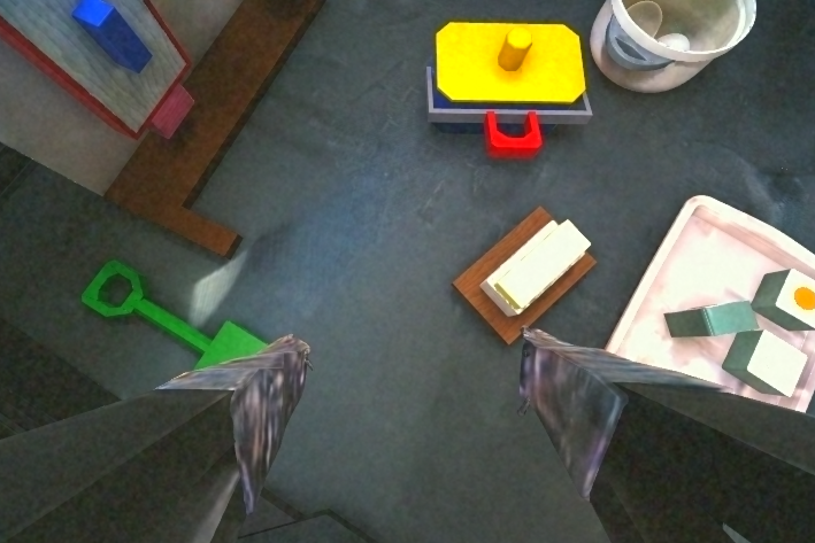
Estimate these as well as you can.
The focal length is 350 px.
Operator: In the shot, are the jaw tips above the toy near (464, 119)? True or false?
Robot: False.
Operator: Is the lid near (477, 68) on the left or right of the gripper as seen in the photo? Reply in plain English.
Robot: Hmm, right.
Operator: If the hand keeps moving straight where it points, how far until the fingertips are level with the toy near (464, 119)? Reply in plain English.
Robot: The toy near (464, 119): 0.252 m.
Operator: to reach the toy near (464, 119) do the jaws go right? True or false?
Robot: true
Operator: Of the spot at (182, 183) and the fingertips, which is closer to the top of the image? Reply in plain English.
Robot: The spot at (182, 183) is nearer the top of the image than the fingertips.
